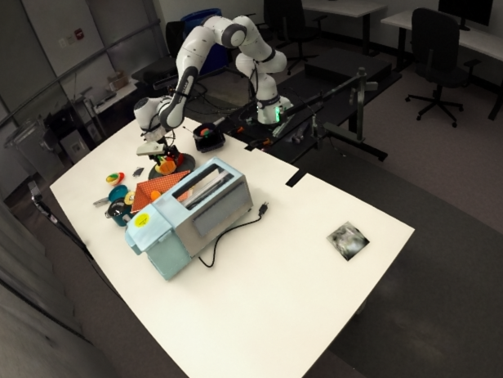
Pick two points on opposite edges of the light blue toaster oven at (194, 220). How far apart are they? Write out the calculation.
True span ≈ 24.6 cm
Edge pixels: (169, 189), (211, 240)
Span in pixels = √((211 - 169)² + (240 - 189)²) = 66 px
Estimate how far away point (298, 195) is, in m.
1.315
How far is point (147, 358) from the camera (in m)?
1.723
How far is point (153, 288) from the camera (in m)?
1.115
